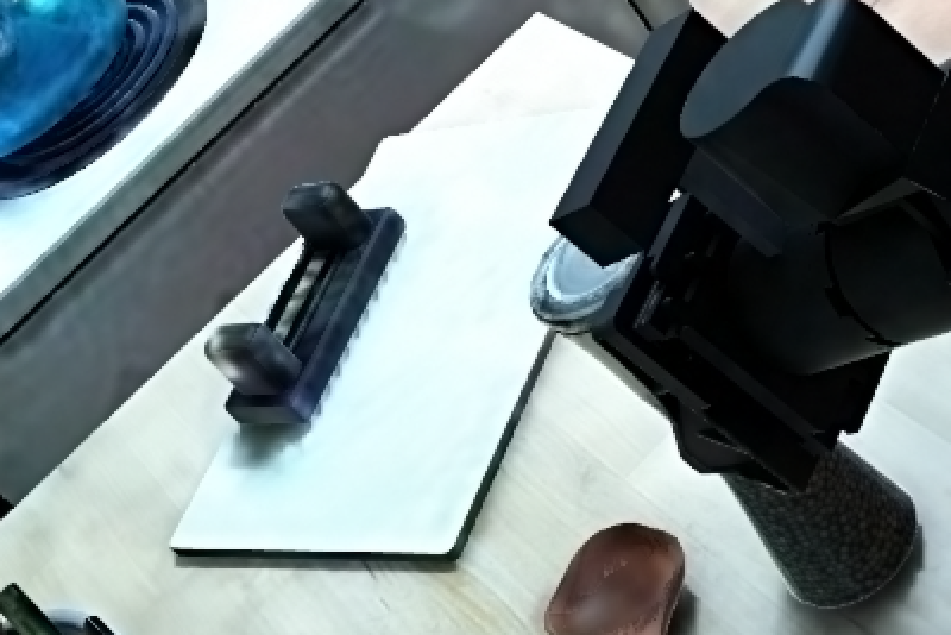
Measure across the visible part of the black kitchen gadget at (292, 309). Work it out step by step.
Real size ≈ 14.0 cm
Endpoints: (237, 420), (350, 195)
Size in the image = sqrt((350 - 237)^2 + (420 - 195)^2) = 252 px
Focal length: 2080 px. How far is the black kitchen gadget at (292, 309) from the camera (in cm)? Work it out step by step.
Depth = focal length * real size / size in the image = 2080 * 14.0 / 252 = 115.6 cm
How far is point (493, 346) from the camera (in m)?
1.084
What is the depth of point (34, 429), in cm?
145.7
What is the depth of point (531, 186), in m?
1.165
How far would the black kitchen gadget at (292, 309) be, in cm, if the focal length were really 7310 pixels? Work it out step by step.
Depth = focal length * real size / size in the image = 7310 * 14.0 / 252 = 406.1 cm
